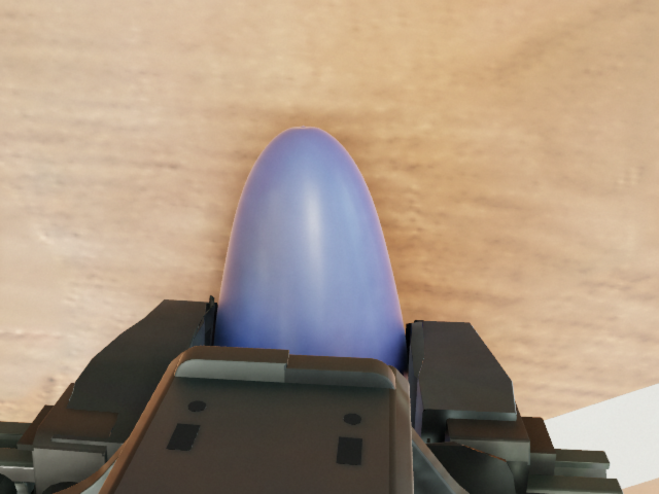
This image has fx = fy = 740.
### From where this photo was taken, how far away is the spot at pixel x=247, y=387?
Approx. 8.0 centimetres

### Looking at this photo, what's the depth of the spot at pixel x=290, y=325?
Approx. 12.8 centimetres

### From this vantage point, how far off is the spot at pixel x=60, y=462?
Approx. 10.6 centimetres

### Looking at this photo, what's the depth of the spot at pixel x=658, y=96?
Approx. 15.2 centimetres

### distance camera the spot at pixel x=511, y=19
Approx. 14.6 centimetres

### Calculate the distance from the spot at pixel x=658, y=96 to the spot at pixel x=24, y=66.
Approx. 12.8 centimetres

